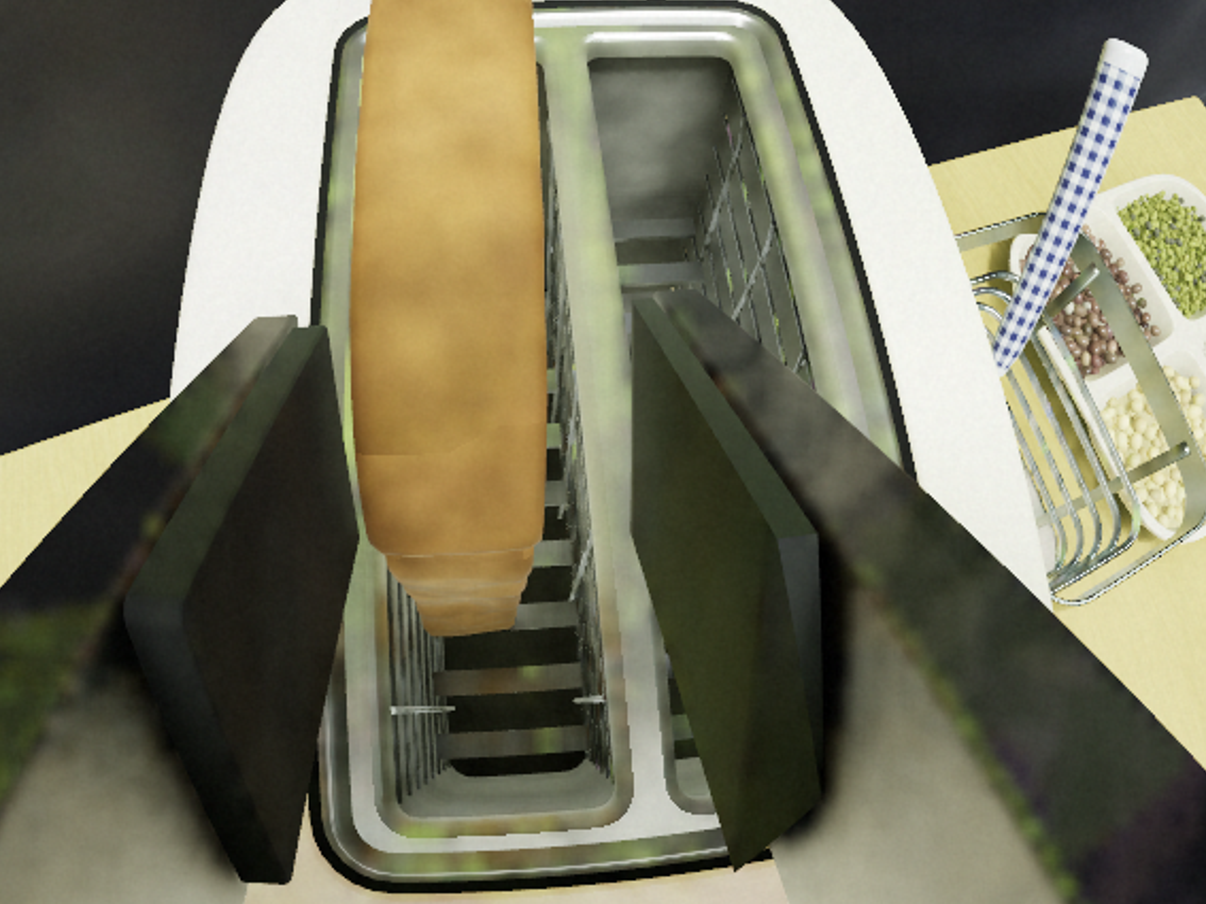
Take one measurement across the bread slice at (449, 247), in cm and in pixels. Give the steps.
Actual span ≈ 1.5 cm
Edge pixels: (353, 247), (543, 247)
Span in the image = 543 − 353 = 190 px
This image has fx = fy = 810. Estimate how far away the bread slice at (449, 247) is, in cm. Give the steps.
Distance = focal length × actual span / span in the image = 810 × 1.5 / 190 = 6.4 cm
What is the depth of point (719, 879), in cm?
8.4
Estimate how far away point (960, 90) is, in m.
0.43
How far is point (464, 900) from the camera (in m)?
0.08
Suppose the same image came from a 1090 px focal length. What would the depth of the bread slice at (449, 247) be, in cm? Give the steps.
Distance = focal length × actual span / span in the image = 1090 × 1.5 / 190 = 8.6 cm
